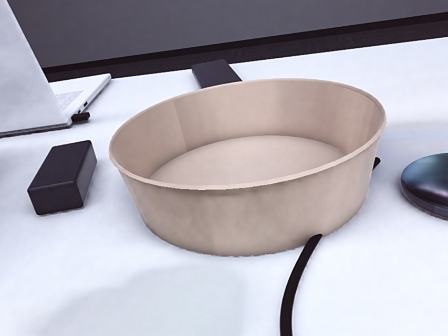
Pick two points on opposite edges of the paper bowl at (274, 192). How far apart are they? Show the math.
Physical size ≈ 14.5 cm
Edge pixels: (125, 184), (376, 151)
Size in pixels = sqrt((376 - 125)^2 + (184 - 151)^2) = 253 px
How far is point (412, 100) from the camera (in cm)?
40.4
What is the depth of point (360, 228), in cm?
24.7
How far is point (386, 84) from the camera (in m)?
0.455
